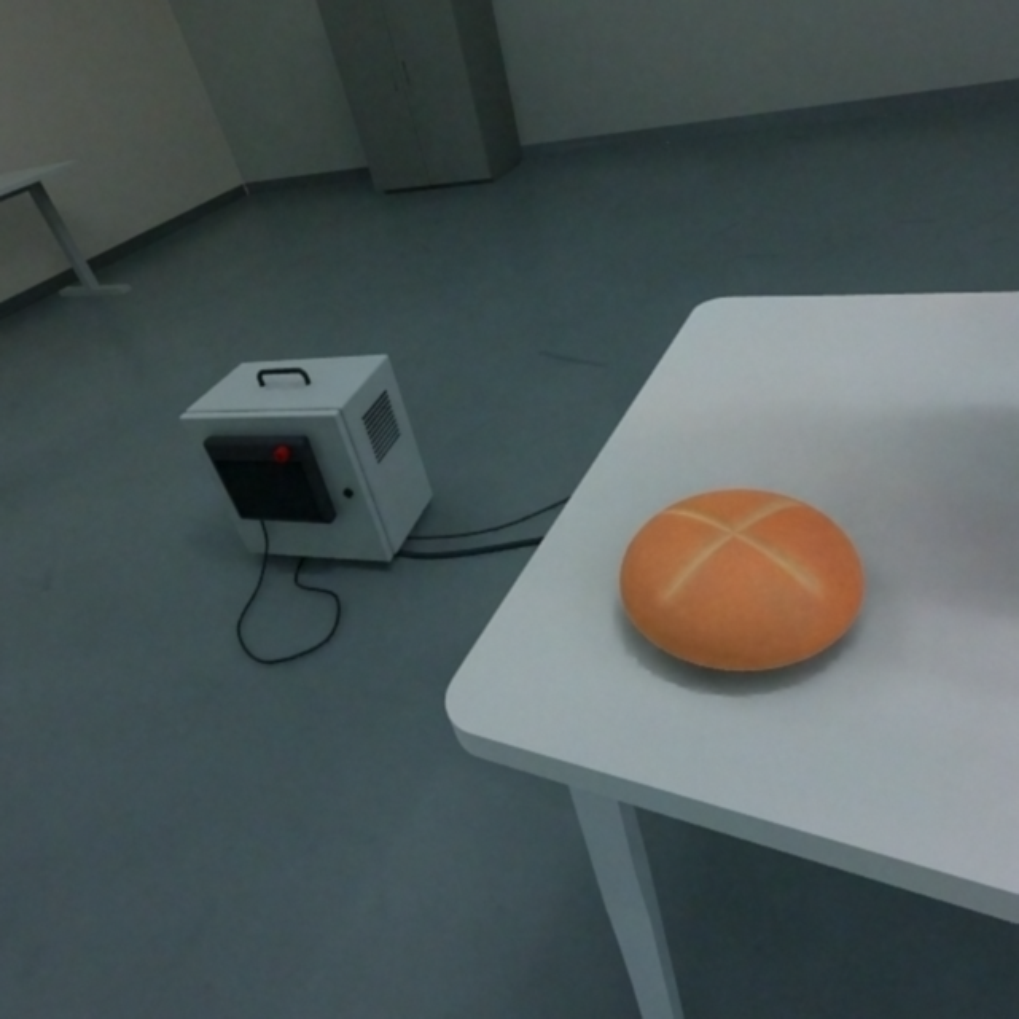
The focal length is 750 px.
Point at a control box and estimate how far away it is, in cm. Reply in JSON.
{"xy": [285, 467], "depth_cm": 164.4}
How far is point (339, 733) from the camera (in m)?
1.455
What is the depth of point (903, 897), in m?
1.011
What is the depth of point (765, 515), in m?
0.472
